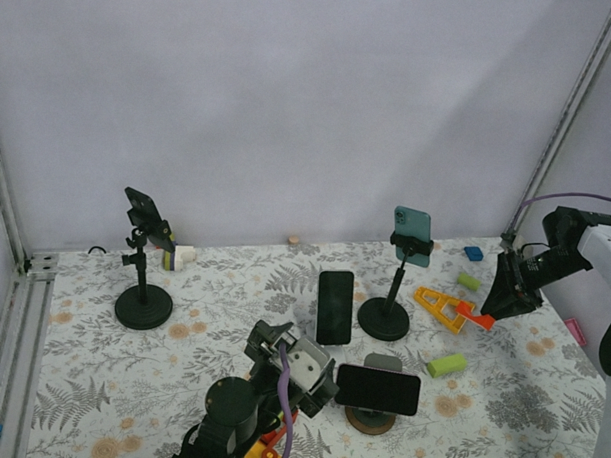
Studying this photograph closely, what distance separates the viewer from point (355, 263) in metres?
1.345

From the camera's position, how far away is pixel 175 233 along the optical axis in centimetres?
130.3

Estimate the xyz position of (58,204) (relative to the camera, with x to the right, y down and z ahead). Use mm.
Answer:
(-519, -52, 1189)

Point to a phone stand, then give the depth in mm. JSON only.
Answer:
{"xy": [383, 424], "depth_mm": 1017}

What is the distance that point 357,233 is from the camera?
1417 millimetres

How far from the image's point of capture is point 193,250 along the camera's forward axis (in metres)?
1.257

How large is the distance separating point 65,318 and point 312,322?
0.488m

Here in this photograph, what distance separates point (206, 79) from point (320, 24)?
236 millimetres

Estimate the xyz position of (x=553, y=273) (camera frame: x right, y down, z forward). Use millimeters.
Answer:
(440, 78, 1002)

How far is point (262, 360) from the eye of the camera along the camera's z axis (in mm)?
700

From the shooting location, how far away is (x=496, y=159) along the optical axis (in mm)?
1342

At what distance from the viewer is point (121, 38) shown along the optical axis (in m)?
0.988

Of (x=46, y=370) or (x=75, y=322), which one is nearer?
(x=46, y=370)

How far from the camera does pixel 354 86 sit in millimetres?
1140

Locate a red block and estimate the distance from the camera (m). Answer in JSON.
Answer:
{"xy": [480, 320], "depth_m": 1.061}

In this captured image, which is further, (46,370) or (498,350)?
(498,350)

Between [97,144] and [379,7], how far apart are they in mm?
602

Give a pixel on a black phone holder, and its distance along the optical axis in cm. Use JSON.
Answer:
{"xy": [144, 300], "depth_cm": 112.5}

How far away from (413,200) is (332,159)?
0.834ft

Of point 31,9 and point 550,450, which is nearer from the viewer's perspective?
point 31,9
